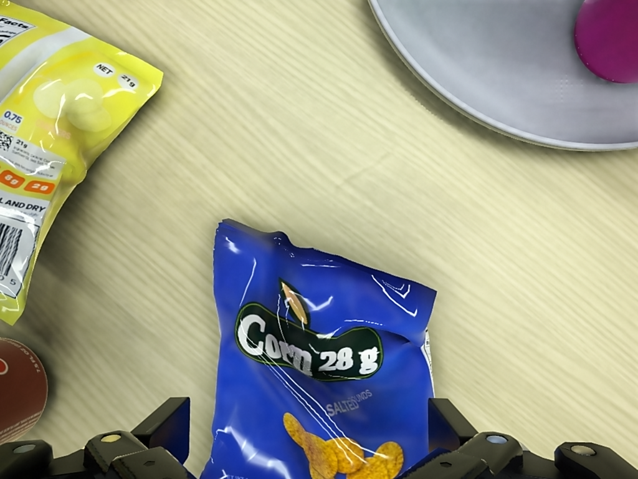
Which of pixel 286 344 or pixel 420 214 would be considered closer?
pixel 286 344

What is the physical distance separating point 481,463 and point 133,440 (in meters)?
0.083

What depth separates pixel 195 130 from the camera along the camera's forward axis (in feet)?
0.825

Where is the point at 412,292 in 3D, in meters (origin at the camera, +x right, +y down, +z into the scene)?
(0.044, 0.025, 0.205)

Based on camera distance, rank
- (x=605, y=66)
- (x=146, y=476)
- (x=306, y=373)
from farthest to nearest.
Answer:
(x=605, y=66)
(x=306, y=373)
(x=146, y=476)

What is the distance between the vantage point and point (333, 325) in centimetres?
19.8

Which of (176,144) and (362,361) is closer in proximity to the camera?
(362,361)

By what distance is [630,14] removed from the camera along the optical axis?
0.198m

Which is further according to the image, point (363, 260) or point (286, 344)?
point (363, 260)

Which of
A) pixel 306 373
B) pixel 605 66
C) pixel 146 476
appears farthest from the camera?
pixel 605 66

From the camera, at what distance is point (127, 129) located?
0.827ft

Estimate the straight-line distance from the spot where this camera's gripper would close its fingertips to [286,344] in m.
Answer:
0.045

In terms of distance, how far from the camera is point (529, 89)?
248 millimetres

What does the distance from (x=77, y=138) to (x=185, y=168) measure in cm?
5.6

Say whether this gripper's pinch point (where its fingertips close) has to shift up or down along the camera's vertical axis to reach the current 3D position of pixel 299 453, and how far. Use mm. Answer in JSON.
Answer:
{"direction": "down", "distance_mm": 35}

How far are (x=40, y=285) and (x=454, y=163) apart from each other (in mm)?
246

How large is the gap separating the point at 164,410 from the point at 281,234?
11.0cm

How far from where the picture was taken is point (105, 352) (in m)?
0.245

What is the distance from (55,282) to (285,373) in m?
0.150

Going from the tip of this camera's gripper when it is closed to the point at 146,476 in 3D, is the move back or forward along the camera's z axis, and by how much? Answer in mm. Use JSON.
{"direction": "back", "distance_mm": 84}

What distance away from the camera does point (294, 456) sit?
0.210 meters

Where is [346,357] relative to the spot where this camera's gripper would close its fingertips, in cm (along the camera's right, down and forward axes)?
(1.7, -1.1, 3.9)

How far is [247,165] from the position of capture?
0.250m

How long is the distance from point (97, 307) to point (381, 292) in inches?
6.33

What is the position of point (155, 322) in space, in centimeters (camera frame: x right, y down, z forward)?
(-9.2, 4.7, 24.5)

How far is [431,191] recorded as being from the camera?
24.8 cm

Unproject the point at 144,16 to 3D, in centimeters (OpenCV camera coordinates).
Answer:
(-10.3, -13.1, 25.6)
